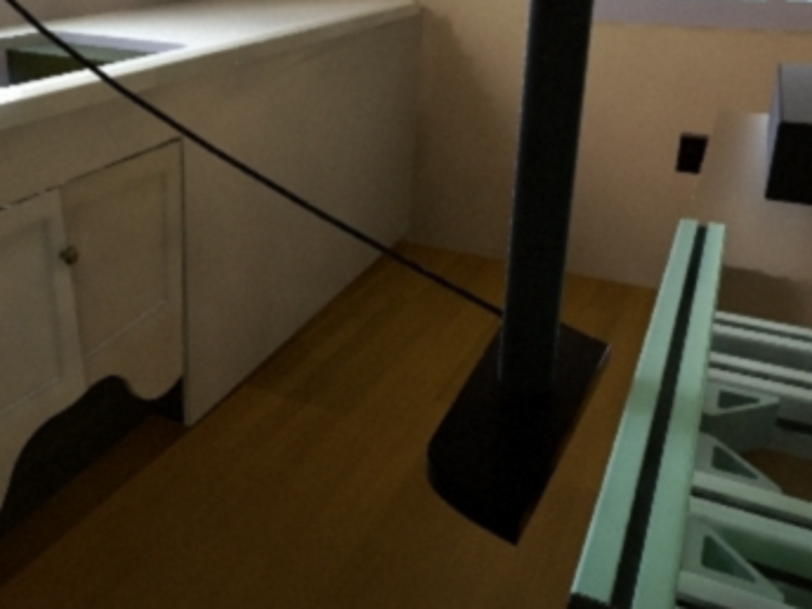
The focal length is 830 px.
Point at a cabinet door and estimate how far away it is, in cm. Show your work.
Position in the image: (114, 246)
Edges: (119, 161), (119, 377)
Size in the image = 377 - 161 = 216 px
Physical size ≈ 45.7 cm
Distance from the camera = focal length × physical size / size in the image = 830 × 45.7 / 216 = 175.6 cm
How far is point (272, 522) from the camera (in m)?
1.723
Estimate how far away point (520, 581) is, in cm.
156.8
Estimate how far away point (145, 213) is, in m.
1.714
